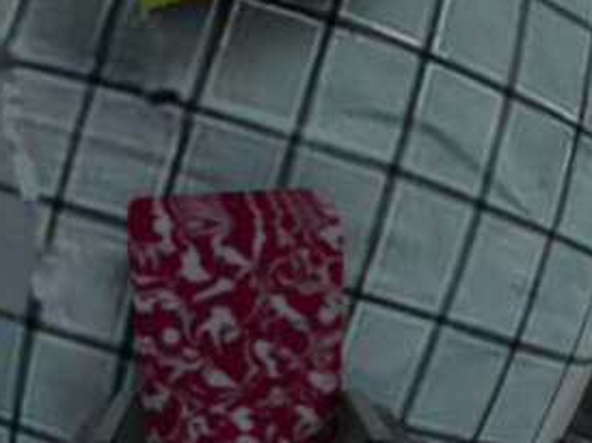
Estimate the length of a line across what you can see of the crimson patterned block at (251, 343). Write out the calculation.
Physical size ≈ 5.8 cm
Opposite edges: (138, 349), (340, 340)
Apparent size = √((340 − 138)² + (349 − 340)²) = 202 px
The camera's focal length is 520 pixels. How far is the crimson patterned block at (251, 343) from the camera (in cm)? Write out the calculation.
Depth = focal length × physical size ÷ apparent size = 520 × 5.8 ÷ 202 = 14.9 cm
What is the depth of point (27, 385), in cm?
19.8
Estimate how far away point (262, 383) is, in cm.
14.6
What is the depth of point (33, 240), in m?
0.189
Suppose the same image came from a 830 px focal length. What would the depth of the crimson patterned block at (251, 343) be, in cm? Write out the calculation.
Depth = focal length × physical size ÷ apparent size = 830 × 5.8 ÷ 202 = 23.8 cm
